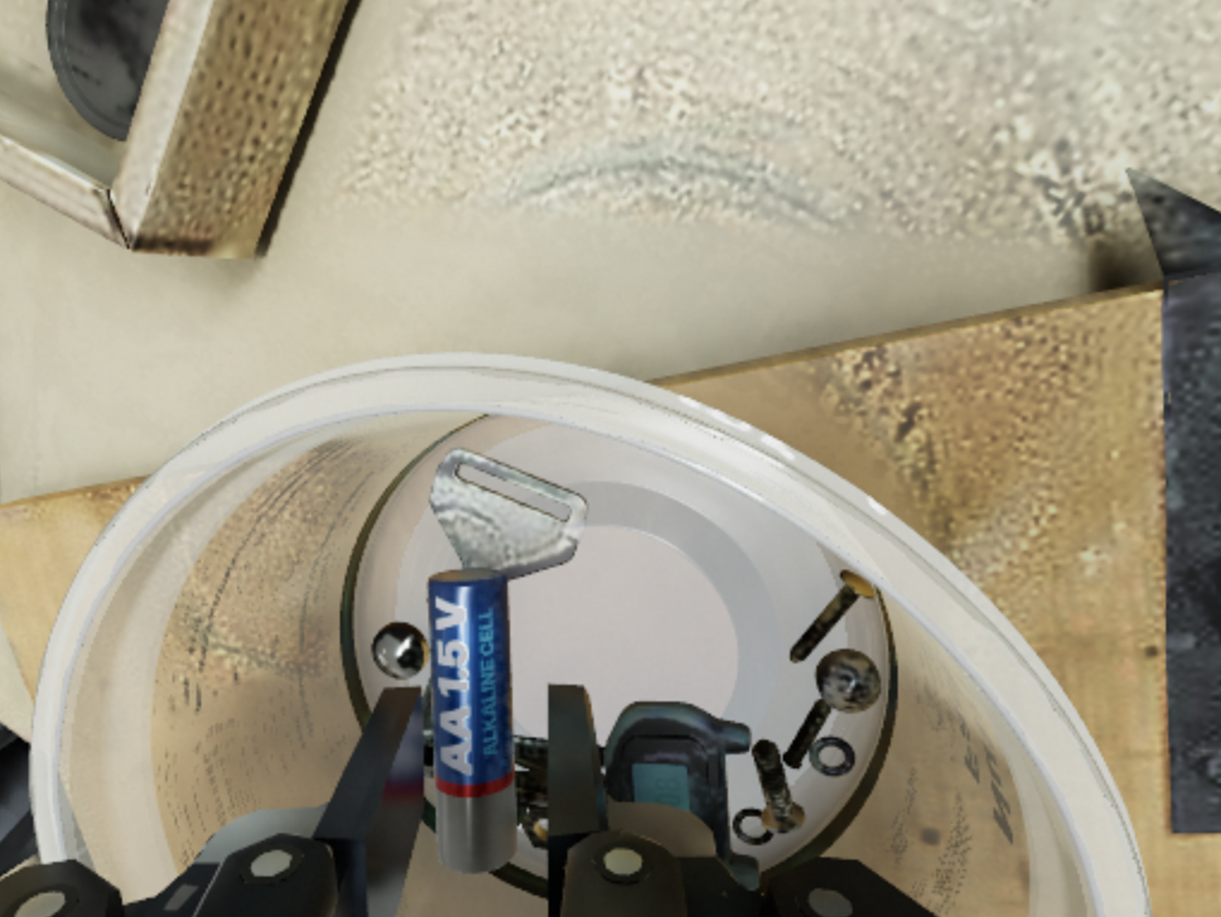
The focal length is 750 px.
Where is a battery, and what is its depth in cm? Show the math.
Location: (470, 623)
Endpoints: (467, 567), (478, 873)
Size in the image = √((478 - 467)² + (873 - 567)²) = 306 px
Real size ≈ 5.0 cm
Distance = focal length · real size / size in the image = 750 · 5.0 / 306 = 12.3 cm
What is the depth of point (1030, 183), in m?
0.127
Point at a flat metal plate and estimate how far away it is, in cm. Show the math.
Location: (463, 508)
Endpoints: (431, 494), (574, 552)
Size in the image = √((574 - 431)² + (552 - 494)²) = 154 px
Real size ≈ 2.8 cm
Distance = focal length · real size / size in the image = 750 · 2.8 / 154 = 13.6 cm
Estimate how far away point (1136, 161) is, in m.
0.123
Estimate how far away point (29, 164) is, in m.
0.127
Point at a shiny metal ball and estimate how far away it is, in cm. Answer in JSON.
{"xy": [391, 642], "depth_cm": 14.4}
